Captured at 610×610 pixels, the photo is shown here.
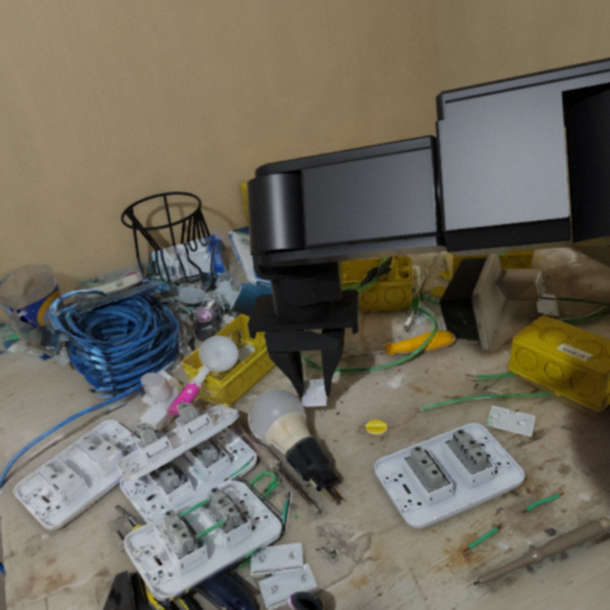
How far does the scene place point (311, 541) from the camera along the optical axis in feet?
1.693

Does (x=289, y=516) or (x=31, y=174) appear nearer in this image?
(x=289, y=516)

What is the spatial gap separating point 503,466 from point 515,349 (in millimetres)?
139

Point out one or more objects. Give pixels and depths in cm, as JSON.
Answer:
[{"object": "yellow wall box", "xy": [536, 347], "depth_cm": 61.5}, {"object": "wired white outlet plate", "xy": [210, 519], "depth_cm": 51.8}, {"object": "light bulb", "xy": [271, 425], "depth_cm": 57.7}]

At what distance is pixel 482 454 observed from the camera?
528 mm

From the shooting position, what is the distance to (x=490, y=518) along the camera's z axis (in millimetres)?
515

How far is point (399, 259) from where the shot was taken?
0.789m

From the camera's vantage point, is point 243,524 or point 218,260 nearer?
point 243,524

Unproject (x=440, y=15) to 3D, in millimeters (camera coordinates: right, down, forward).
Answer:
(208, -443, 929)

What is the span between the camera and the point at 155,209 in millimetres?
868

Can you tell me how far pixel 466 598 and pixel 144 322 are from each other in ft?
1.500

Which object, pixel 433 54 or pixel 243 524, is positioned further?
pixel 433 54

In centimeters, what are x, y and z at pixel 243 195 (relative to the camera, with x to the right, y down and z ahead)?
(-9.2, -16.3, 90.8)

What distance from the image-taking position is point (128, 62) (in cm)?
76.1

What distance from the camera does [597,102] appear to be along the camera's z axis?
360mm

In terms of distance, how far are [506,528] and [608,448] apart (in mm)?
136

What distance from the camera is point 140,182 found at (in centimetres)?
83.9

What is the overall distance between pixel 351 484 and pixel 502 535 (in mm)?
136
